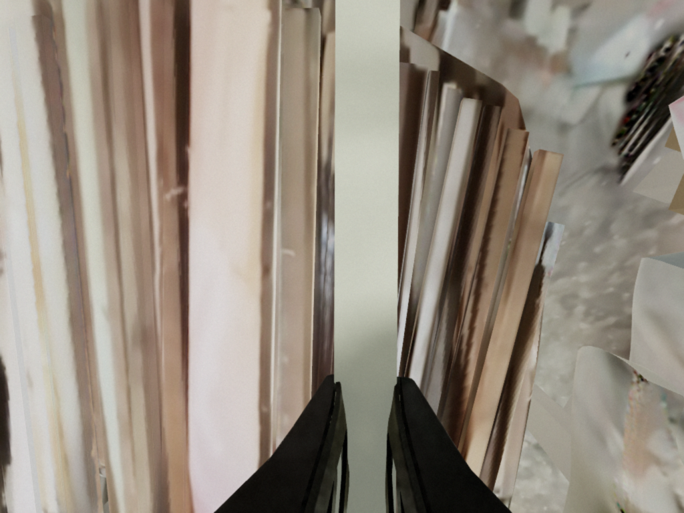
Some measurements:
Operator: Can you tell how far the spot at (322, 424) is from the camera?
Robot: 7.3 cm
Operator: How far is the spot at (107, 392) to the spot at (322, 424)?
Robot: 23.0 cm
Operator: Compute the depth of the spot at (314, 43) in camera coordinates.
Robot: 23.8 cm
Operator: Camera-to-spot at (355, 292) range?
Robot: 9.0 cm
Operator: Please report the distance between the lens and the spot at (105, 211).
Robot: 24.0 cm
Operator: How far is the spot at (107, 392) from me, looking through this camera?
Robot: 24.7 cm
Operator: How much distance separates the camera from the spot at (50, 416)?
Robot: 25.6 cm
